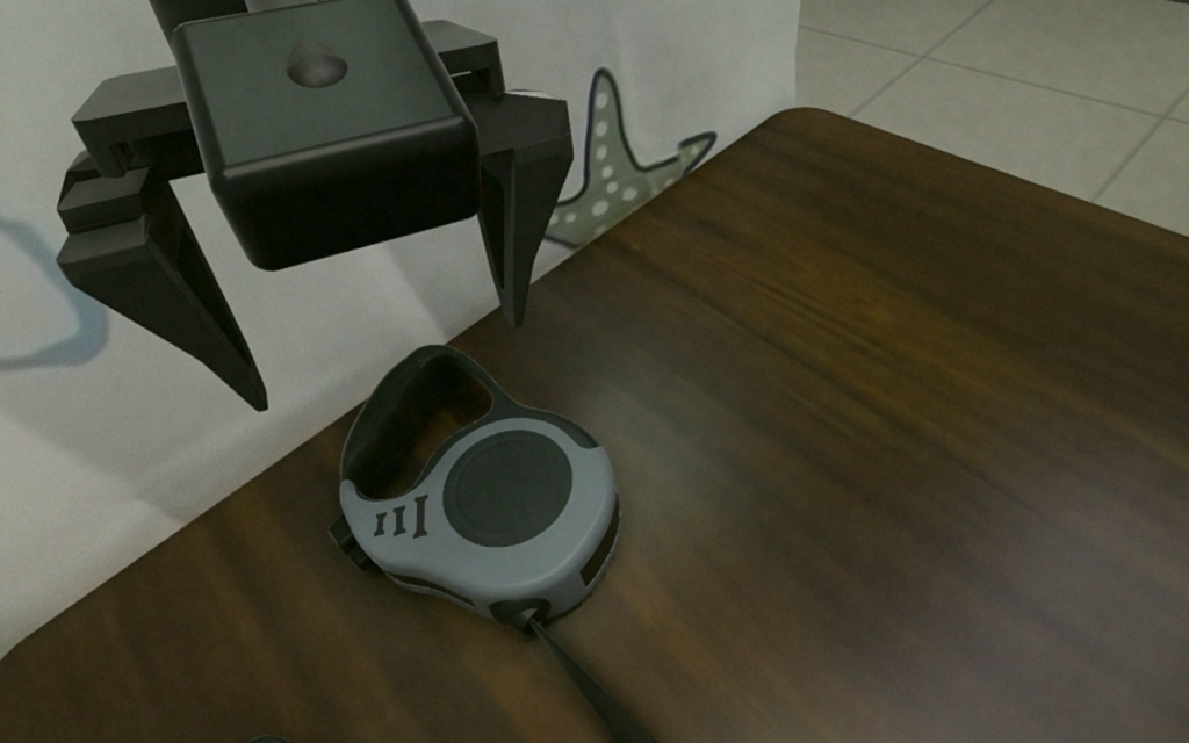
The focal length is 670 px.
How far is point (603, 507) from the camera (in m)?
0.27
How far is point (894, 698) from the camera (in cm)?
24.8
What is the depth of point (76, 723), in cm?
28.5
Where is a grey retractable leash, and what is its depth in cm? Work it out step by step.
Pixel: (513, 495)
Endpoints: (419, 593), (533, 408)
Size in the image = √((533 − 419)² + (593 − 408)²) = 217 px
True size ≈ 9.3 cm
Depth = focal length × true size ÷ size in the image = 670 × 9.3 ÷ 217 = 28.7 cm
